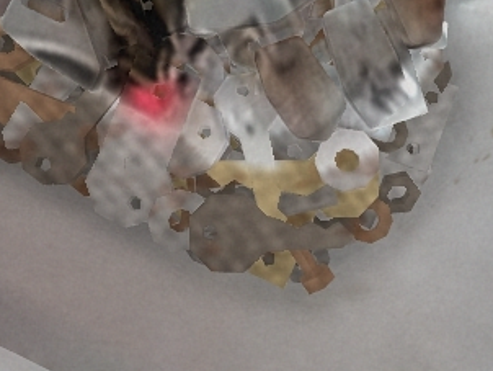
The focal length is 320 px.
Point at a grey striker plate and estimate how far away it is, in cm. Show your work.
Pixel: (72, 53)
Edge pixels: (42, 62), (81, 0)
Span in the image = sqrt((81 - 42)^2 + (62 - 0)^2) = 73 px
Actual span: about 1.7 cm
Distance from the camera = focal length * actual span / span in the image = 320 * 1.7 / 73 = 7.5 cm
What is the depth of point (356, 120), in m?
0.082
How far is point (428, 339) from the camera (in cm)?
6.2
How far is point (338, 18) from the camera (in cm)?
7.5
